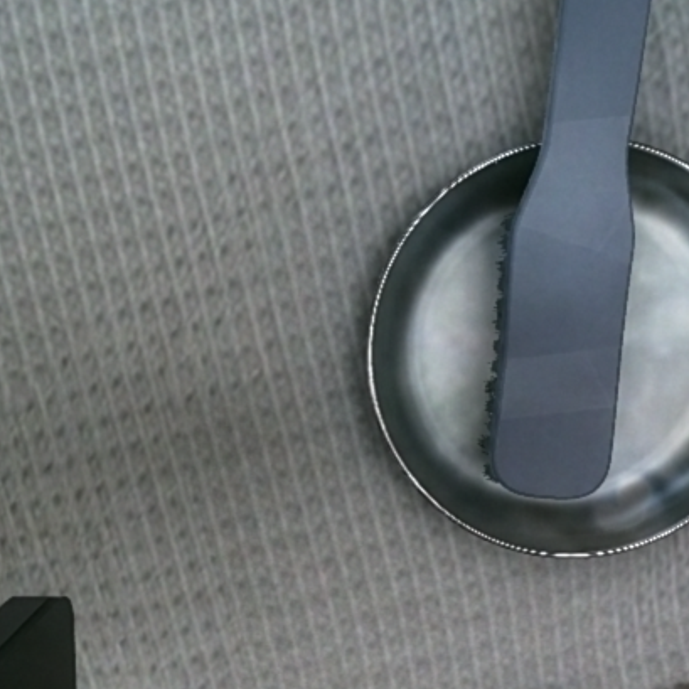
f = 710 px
How far is the grey brush at pixel (568, 201) from the point at (320, 659)?
[1] 9 centimetres [2] 18 centimetres
=> 2
If I'm looking through this camera, how far away is the grey brush at pixel (568, 201)?
[1] 22 centimetres [2] 33 centimetres
=> 1
Estimate the camera's range to the point at (635, 578).
[1] 26 centimetres [2] 36 centimetres
=> 1
